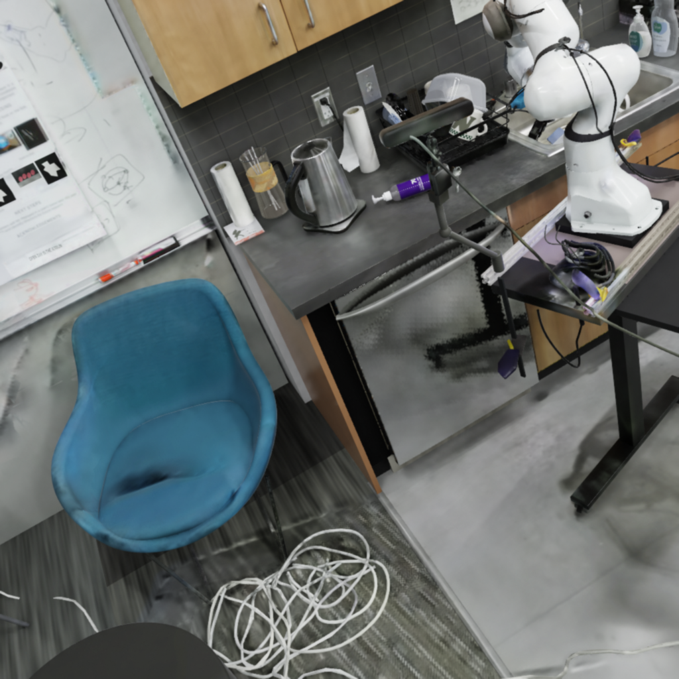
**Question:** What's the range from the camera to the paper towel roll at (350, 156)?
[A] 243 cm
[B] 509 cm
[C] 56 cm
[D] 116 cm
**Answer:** A

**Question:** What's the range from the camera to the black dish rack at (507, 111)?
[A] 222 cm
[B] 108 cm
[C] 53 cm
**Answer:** A

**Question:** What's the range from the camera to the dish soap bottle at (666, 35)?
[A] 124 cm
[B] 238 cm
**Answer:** B

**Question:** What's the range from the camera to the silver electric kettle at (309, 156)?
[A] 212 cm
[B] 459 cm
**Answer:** A

